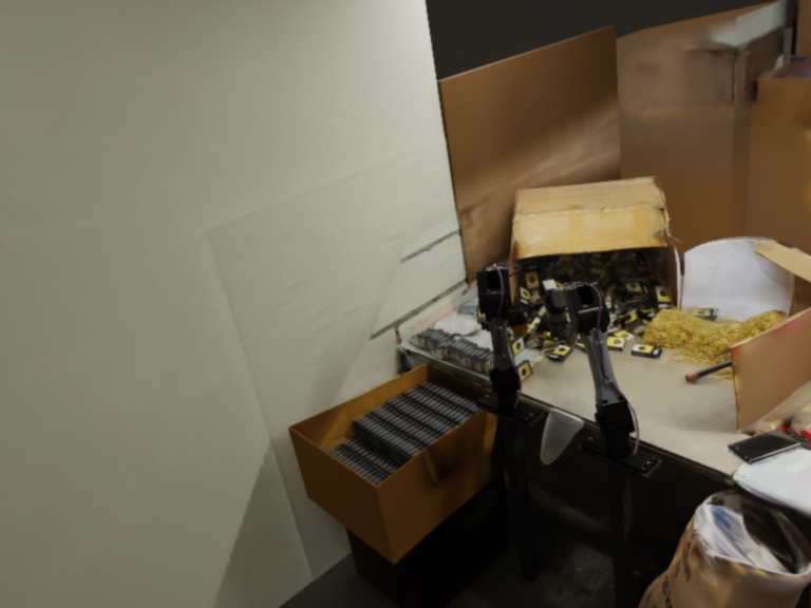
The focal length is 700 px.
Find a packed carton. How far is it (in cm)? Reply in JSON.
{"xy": [409, 470], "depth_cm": 204.5}
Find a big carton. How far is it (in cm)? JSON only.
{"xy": [558, 231], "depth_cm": 251.1}
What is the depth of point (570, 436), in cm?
208.4
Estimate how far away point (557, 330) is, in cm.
221.9
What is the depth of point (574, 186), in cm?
277.9
